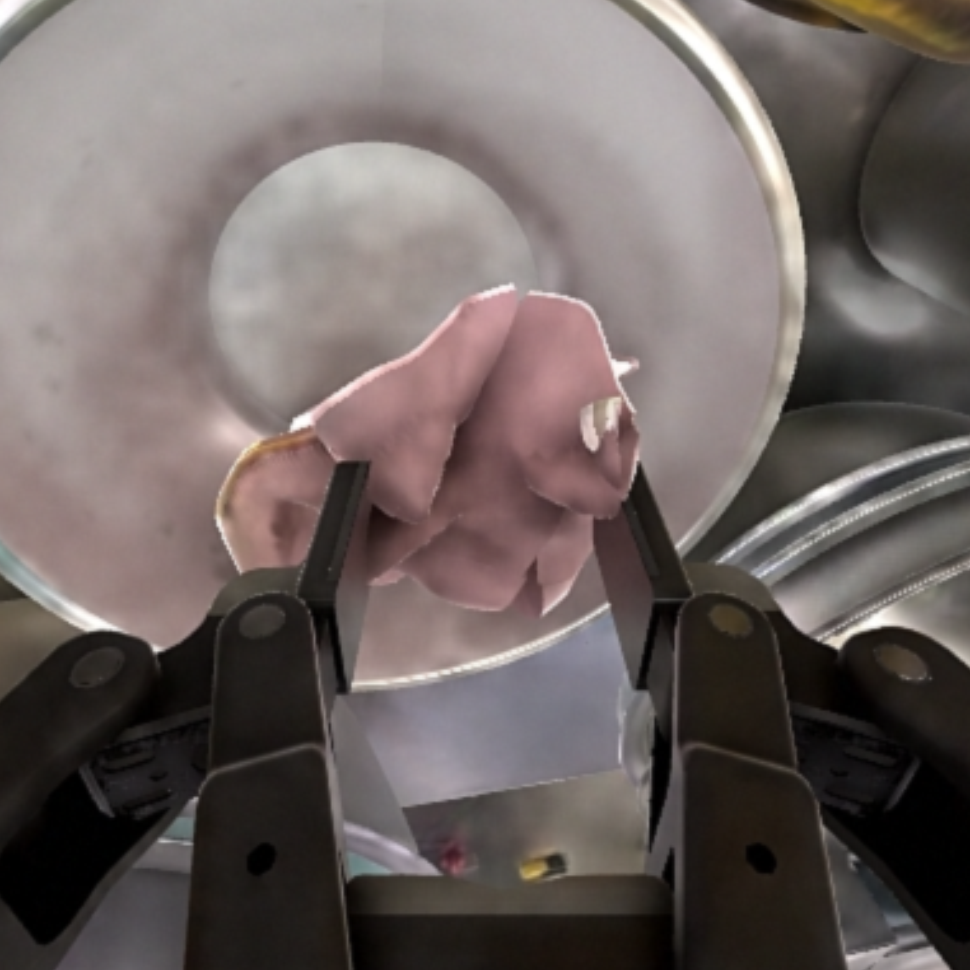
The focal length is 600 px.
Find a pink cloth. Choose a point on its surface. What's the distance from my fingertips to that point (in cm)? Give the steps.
Where the fingertips would meet: at (486, 491), depth ≈ 12.4 cm
Pink cloth: at (505, 467), depth ≈ 12.6 cm
Forward = object depth − fingertip depth = 12.6 − 12.4 = 0.2 cm
Right of the fingertips ≈ 0.4 cm
Down from the fingertips ≈ -0.4 cm
Distance = √(forward² + right² + down²) = √(0.2² + 0.4² + (-0.4)²) = 0.6 cm
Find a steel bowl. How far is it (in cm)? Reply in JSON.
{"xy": [927, 479], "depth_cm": 18.1}
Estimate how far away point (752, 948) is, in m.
0.045
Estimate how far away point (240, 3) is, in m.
0.129
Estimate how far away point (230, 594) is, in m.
0.089
